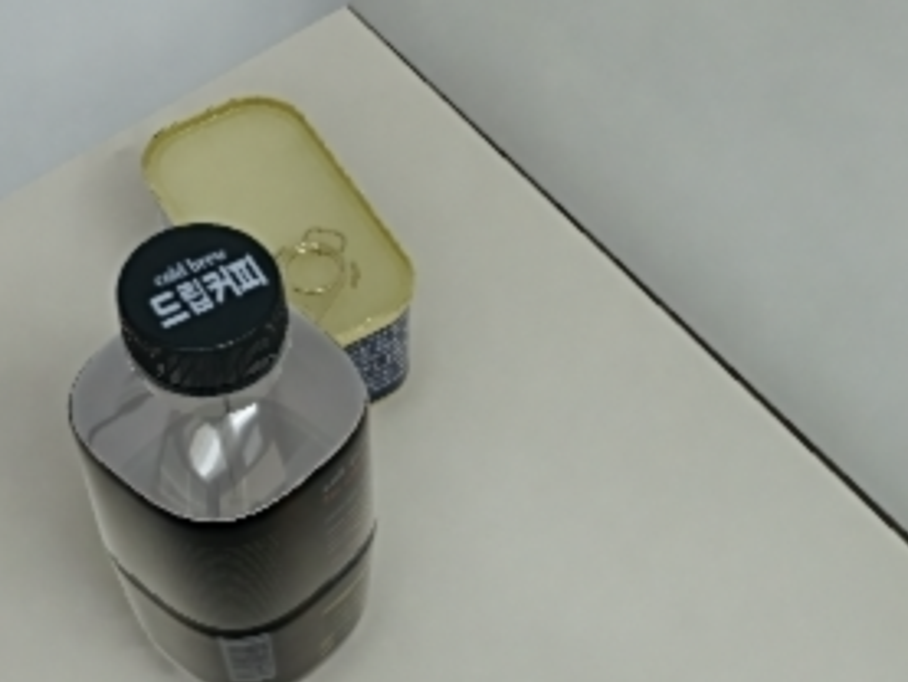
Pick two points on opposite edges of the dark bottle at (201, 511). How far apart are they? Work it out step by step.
Actual size ≈ 7.3 cm
Endpoints: (98, 525), (376, 488)
Size in pixels = √((376 − 98)² + (525 − 488)²) = 280 px
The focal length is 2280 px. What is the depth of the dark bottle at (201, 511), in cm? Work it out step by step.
Distance = focal length × actual size / size in pixels = 2280 × 7.3 / 280 = 59.4 cm
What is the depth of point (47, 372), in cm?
72.1
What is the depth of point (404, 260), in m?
0.70
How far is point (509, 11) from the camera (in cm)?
72.9
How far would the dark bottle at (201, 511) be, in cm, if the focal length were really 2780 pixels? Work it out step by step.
Distance = focal length × actual size / size in pixels = 2780 × 7.3 / 280 = 72.5 cm
